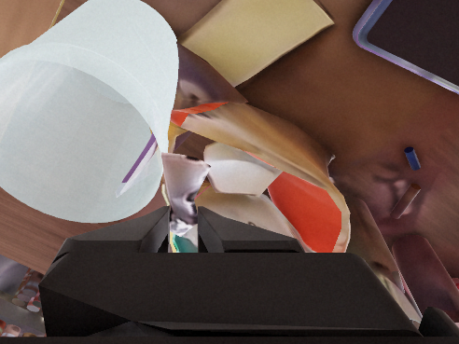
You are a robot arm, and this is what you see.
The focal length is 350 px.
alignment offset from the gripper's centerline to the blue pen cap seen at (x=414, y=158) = right by 21.8 cm, down by 3.5 cm
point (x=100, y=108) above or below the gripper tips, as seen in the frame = above
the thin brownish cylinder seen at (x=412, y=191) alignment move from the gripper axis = right by 23.2 cm, down by 7.4 cm
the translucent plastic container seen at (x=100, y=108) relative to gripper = left by 7.9 cm, up by 1.0 cm, forward by 19.1 cm
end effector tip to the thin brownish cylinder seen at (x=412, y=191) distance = 30.6 cm
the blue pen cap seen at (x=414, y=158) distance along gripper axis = 17.7 cm
